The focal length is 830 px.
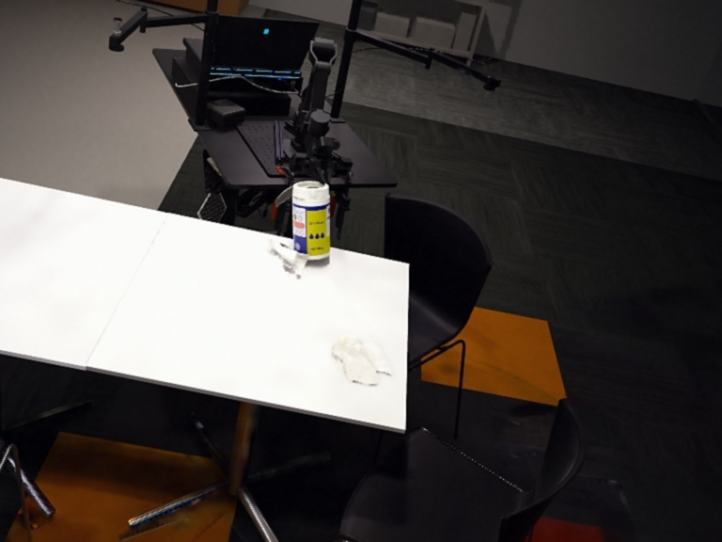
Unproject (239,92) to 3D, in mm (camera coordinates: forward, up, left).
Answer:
(3043, 650, 444)

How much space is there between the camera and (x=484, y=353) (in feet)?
11.636

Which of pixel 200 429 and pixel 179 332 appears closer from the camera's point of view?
pixel 179 332

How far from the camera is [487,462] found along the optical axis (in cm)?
298.8

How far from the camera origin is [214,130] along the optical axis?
291.8 cm

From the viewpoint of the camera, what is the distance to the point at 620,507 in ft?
9.624

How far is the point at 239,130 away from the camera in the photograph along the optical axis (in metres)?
2.929

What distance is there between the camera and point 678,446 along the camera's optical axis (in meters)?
3.286

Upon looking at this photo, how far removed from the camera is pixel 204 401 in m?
2.957

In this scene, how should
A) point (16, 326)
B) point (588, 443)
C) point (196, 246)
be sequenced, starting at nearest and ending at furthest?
point (16, 326) < point (196, 246) < point (588, 443)

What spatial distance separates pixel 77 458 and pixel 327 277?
0.995 metres

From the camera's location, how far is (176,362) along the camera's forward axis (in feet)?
6.531

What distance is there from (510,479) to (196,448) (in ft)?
3.586

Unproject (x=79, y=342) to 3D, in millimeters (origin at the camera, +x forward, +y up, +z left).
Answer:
(1978, -171, 668)

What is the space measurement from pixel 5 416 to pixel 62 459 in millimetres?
272

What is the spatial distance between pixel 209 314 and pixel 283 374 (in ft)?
0.928
